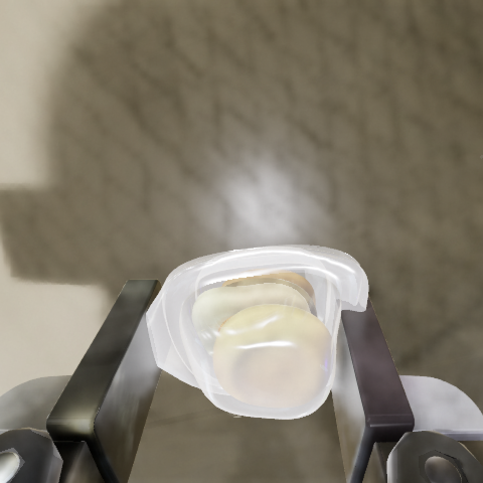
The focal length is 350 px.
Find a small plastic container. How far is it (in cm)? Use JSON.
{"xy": [257, 315], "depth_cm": 6.2}
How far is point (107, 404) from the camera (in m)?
0.055
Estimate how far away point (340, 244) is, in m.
0.109
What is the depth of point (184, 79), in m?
0.093
